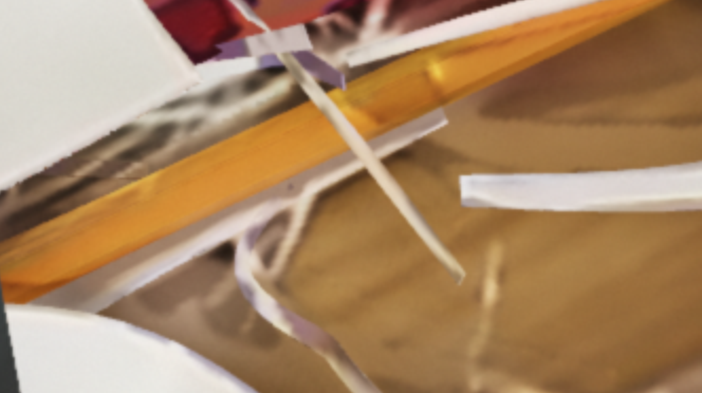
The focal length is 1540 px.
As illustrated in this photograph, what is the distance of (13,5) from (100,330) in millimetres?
36

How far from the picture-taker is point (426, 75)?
17.6cm

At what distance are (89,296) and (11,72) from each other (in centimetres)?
3.3

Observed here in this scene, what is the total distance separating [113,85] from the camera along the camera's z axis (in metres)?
0.146

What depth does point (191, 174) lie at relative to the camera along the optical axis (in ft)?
0.567

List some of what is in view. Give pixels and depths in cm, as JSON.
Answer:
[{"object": "orange strip", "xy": [197, 184], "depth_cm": 17.3}, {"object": "slotted white paper", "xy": [37, 28], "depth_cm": 15.3}, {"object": "bent white strip", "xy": [694, 180], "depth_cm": 17.7}]

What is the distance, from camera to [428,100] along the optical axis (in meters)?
0.177

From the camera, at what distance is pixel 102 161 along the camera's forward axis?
0.585 ft

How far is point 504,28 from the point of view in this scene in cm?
17.8

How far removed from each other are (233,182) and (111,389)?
26mm

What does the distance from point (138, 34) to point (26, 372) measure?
41 mm

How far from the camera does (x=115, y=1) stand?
0.151 metres

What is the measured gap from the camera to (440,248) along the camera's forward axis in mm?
161

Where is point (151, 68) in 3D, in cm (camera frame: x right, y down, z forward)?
(-1.9, -1.2, 14.6)

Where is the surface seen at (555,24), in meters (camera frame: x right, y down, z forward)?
(0.024, -0.020, 0.179)
